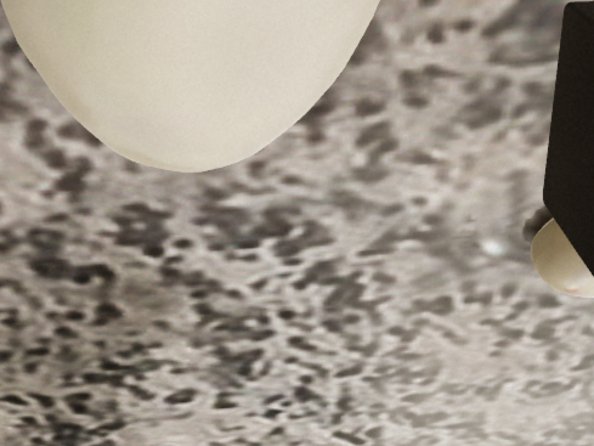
[request] The spot at (544,287) or the spot at (77,9): which one is farther away from the camera?
[reply] The spot at (544,287).
[request] Depth reading at the spot at (73,417)?
[reply] 23.1 cm.
[request] Say the depth of the spot at (97,43).
[reply] 11.6 cm.
[request] Tell me if the spot at (129,197) is nearer to the camera than 34 cm. (Y/N)
[reply] Y.
[request] what's the real distance the spot at (179,30) to the spot at (73,417)
[reply] 13.5 cm.
[request] How much distance separates the camera from the spot at (301,56)?
[reply] 12.0 cm.
[request] Could you work out the distance between the spot at (129,197) and the spot at (77,9)?
[reply] 6.4 cm.
[request] What's the range from the camera to the spot at (179,30)?
[reply] 11.5 cm.
